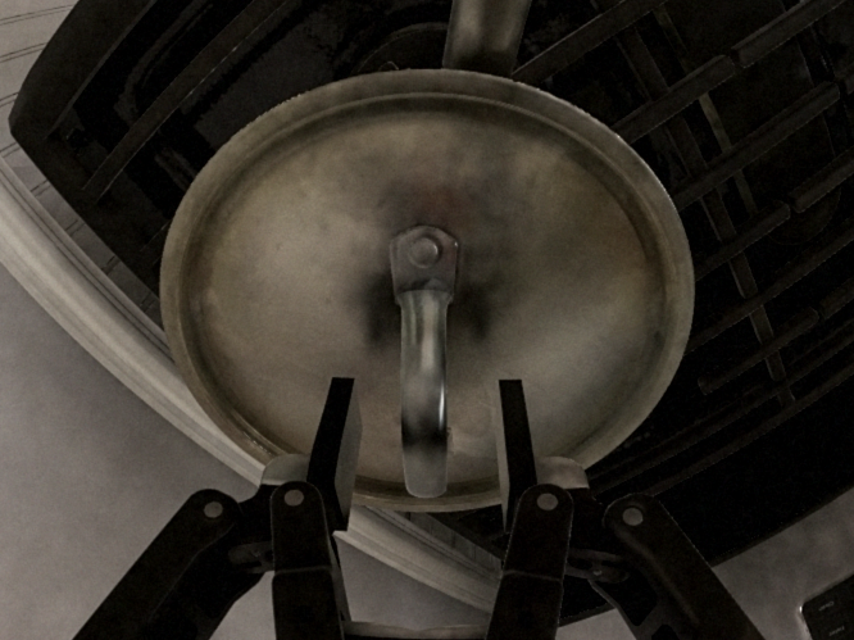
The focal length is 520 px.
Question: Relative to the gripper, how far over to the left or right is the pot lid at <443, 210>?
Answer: Right: 4 mm.

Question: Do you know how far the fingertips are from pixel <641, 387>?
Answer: 95 mm.

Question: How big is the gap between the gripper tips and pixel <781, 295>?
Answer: 351 mm.

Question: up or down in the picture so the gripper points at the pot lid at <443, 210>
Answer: Up.

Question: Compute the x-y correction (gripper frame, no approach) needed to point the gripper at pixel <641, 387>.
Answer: Right: 83 mm; down: 31 mm.

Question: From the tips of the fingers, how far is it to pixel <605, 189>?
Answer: 84 mm.

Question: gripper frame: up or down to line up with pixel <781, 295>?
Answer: Down.

